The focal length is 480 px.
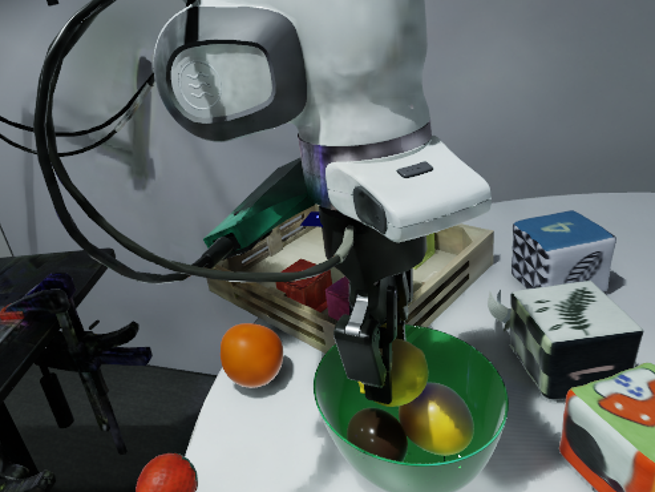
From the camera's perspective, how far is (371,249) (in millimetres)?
341

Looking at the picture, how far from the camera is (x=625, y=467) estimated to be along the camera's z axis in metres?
0.393

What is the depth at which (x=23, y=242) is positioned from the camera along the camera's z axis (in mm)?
1539

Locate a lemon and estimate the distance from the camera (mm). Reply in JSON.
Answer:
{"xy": [411, 359], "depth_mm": 424}

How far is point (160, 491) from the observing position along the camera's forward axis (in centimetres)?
34.5

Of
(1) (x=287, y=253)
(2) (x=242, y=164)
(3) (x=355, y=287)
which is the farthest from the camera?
(2) (x=242, y=164)

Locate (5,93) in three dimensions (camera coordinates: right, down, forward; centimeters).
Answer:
(-96.5, -45.8, 124.0)

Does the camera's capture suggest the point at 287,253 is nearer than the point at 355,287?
No

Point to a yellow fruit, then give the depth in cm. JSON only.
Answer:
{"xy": [421, 423], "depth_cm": 43.9}

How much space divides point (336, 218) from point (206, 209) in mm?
1017

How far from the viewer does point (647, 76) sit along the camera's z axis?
0.940m

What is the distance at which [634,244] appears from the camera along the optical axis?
746 millimetres

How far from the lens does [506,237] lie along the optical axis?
79.1cm

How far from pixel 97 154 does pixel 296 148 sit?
60.8 centimetres

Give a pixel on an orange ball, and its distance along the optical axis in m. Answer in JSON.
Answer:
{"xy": [257, 345], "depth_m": 0.518}

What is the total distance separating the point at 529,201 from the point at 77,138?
45.30 inches

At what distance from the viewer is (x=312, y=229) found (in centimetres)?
86.9

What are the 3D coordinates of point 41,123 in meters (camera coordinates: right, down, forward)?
(-0.133, -0.058, 0.196)

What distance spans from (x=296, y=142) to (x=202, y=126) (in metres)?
0.852

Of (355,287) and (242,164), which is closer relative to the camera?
(355,287)
